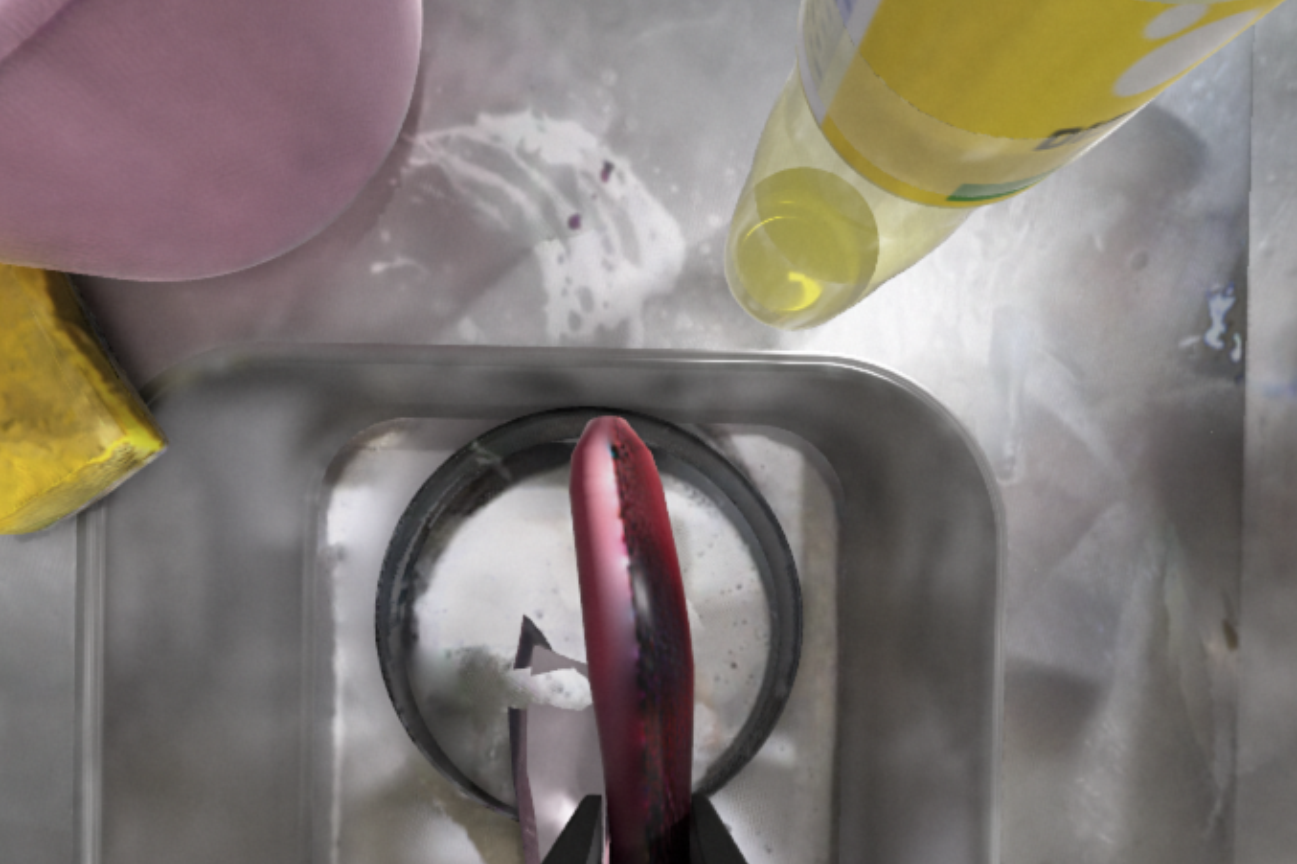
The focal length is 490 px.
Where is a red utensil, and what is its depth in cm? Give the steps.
Pixel: (627, 613)
Edge pixels: (595, 721), (693, 717)
Size in the image = √((693 − 595)² + (721 − 717)²) = 98 px
Actual size ≈ 1.6 cm
Distance = focal length × actual size ÷ size in the image = 490 × 1.6 ÷ 98 = 8.0 cm
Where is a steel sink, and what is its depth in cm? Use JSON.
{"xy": [920, 545], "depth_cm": 28.0}
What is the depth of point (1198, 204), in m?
0.224
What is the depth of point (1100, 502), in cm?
22.5
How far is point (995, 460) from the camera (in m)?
0.226
